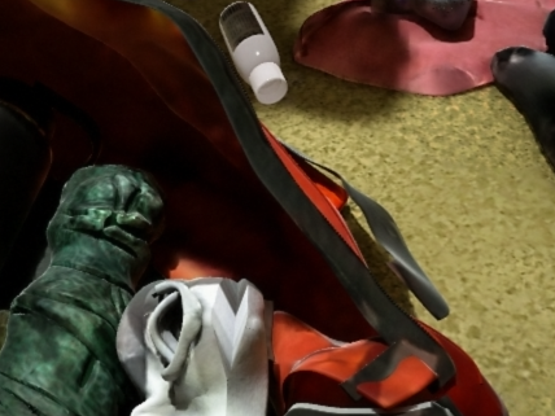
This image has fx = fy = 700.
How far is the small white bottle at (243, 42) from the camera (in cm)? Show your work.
True size ≈ 3.3 cm
Endpoints: (228, 50), (266, 30)
Apparent size = √((266 − 228)² + (50 − 30)²) = 43 px
Distance from the camera = focal length × true size / apparent size = 700 × 3.3 / 43 = 53.7 cm
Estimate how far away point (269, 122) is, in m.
0.525
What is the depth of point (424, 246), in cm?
45.5
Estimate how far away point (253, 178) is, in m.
0.456
